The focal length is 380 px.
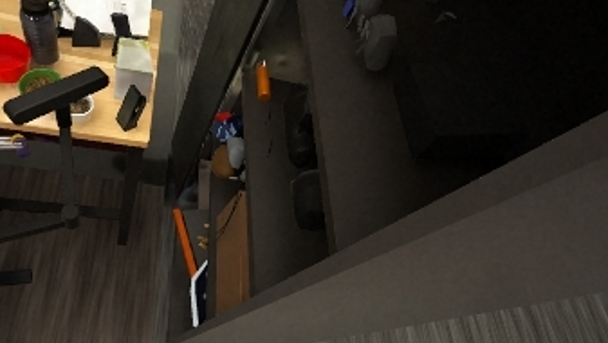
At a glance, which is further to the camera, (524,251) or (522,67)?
(522,67)

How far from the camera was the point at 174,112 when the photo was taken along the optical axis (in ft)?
7.846

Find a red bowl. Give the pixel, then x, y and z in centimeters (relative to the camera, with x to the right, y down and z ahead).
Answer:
[8, 56], at (-90.4, -35.0, 96.9)

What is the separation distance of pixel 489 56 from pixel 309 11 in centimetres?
42.1

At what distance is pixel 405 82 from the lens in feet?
2.616

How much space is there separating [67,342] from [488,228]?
183.1cm

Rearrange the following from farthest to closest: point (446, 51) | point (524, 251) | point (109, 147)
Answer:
1. point (109, 147)
2. point (446, 51)
3. point (524, 251)

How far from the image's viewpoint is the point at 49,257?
64.90 inches

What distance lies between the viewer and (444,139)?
725mm

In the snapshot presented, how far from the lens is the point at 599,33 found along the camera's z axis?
79.0 cm

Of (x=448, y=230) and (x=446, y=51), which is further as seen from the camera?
(x=446, y=51)

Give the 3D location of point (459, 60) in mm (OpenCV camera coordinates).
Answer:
(342, -267, 1020)

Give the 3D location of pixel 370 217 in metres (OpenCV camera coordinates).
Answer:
(0.091, 0.074, 0.656)

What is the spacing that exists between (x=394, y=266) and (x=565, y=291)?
0.348 meters

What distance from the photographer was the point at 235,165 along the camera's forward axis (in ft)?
4.218

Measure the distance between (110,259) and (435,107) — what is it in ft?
5.620

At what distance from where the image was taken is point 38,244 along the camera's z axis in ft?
5.401

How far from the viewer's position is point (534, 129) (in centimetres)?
86.0
